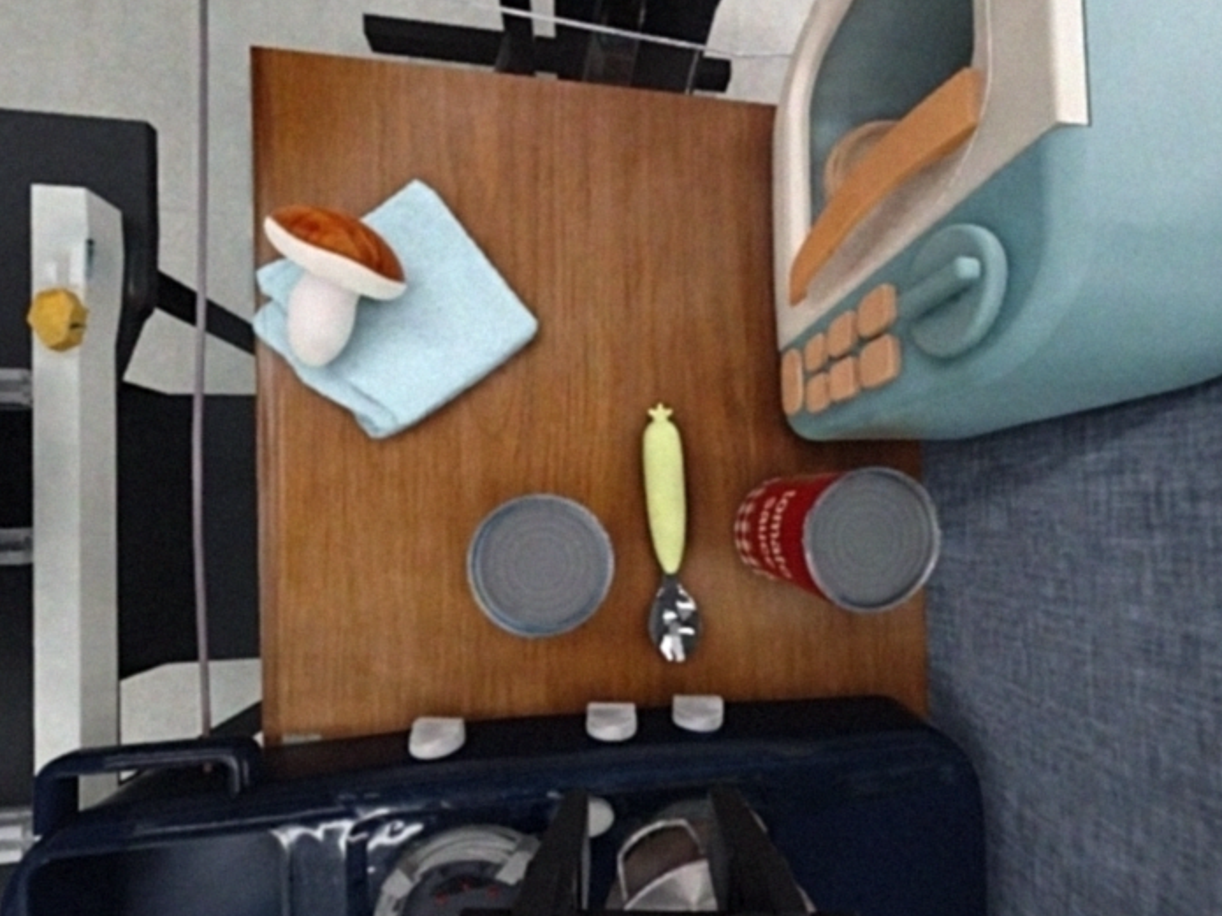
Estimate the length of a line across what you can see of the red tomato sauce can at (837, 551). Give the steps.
True size ≈ 5.9 cm
Edge pixels: (837, 472), (837, 604)
Size in pixels = 604 − 472 = 132 px
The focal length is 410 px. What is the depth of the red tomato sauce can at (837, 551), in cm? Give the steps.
Distance = focal length × true size ÷ size in pixels = 410 × 5.9 ÷ 132 = 18.3 cm
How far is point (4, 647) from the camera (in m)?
0.25
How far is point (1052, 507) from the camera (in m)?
0.21
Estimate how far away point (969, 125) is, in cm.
13.4
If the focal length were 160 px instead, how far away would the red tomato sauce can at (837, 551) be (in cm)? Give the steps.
Distance = focal length × true size ÷ size in pixels = 160 × 5.9 ÷ 132 = 7.2 cm
